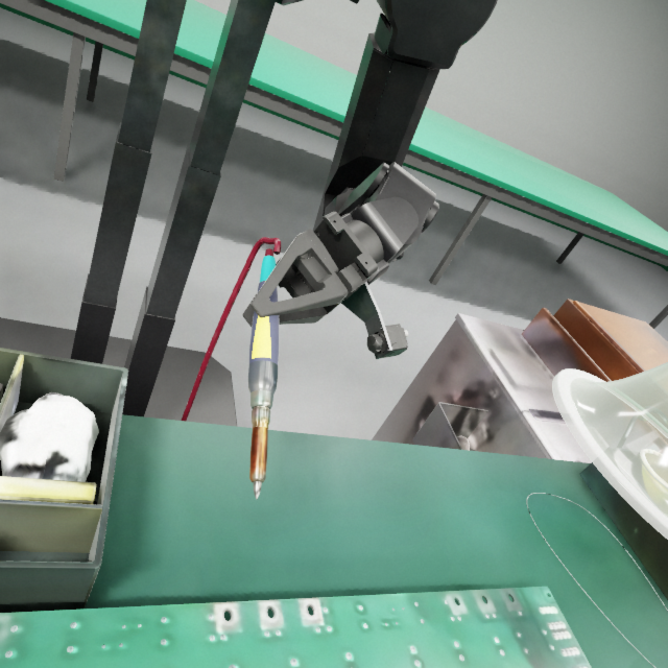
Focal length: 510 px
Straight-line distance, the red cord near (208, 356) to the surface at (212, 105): 34.1 centimetres.
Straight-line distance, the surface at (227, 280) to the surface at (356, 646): 189.4 centimetres.
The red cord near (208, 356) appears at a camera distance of 54.5 centimetres.
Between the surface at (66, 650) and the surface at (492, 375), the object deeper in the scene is the surface at (492, 375).
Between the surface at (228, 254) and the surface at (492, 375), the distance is 146.4 centimetres.
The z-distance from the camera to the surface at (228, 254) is 233.1 centimetres.
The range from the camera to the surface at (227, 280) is 216.0 centimetres.
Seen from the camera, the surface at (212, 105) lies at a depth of 66.4 centimetres.
